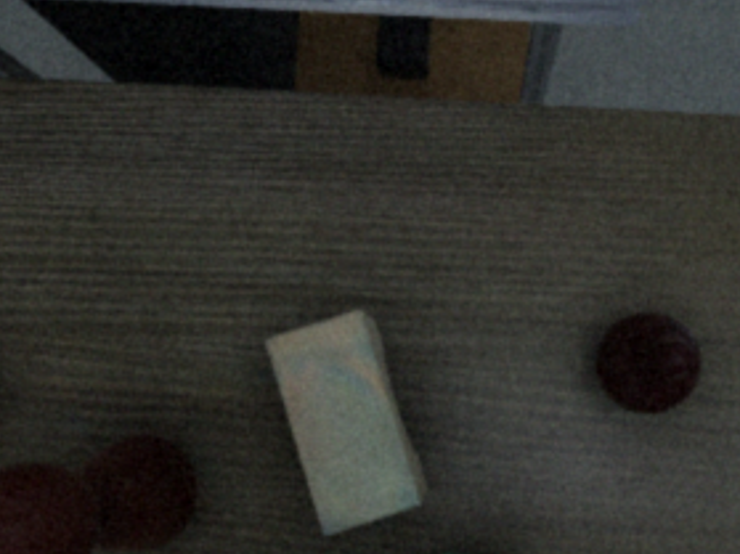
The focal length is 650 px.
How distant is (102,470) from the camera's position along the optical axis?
193 mm

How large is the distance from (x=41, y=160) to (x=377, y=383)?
0.145 meters

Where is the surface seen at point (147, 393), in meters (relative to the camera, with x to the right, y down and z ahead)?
(-0.072, 0.041, 0.227)

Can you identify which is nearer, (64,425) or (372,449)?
(372,449)

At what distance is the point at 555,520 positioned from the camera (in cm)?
19.9

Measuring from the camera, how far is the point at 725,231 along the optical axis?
0.207 metres

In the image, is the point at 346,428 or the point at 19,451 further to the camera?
the point at 19,451

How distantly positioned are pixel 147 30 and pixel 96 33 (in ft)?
0.163

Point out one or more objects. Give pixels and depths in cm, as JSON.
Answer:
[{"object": "cream block", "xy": [340, 383], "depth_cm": 18.9}]

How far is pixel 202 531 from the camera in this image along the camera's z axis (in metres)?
0.216

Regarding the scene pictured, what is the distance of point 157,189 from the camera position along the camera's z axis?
239 mm

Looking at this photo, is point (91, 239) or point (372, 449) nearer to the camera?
point (372, 449)

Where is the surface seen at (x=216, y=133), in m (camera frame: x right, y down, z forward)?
(-0.050, -0.047, 0.240)

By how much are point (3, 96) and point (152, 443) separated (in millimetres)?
131

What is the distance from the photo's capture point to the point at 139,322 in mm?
232

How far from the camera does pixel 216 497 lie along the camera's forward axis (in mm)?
217

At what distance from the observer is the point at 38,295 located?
0.239m

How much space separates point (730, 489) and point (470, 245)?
4.70 inches
